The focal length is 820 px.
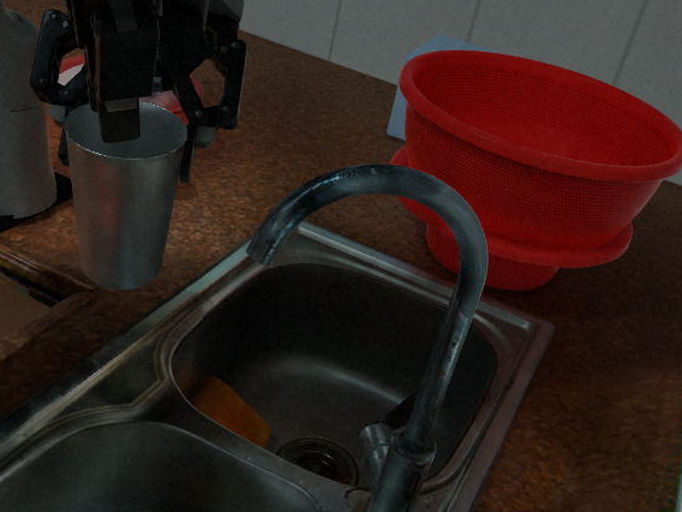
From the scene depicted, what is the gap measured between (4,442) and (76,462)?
0.283 feet

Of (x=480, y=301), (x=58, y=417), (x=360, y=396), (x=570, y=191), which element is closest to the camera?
(x=58, y=417)

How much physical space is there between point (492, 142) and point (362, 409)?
443 millimetres

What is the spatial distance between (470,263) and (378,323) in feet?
1.882

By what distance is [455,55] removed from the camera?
121.2 cm

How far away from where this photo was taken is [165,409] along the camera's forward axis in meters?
0.841

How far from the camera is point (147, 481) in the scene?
86.3cm

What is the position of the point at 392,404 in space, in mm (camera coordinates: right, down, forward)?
(74, 215, 1185)

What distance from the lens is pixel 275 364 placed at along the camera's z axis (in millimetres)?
1198

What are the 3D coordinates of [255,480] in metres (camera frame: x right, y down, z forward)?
(-0.085, 0.221, 0.807)

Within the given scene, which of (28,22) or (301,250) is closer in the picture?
(28,22)

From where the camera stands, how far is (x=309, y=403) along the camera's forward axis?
1164mm

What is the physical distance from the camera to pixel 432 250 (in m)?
1.175

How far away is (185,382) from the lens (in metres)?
0.993

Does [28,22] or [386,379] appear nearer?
[28,22]

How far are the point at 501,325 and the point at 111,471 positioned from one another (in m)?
0.526

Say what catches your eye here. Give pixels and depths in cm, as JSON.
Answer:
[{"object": "steel tumbler", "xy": [132, 183], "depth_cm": 52.7}, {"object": "silver faucet", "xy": [396, 504], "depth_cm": 70.8}]

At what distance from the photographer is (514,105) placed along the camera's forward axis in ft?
4.184
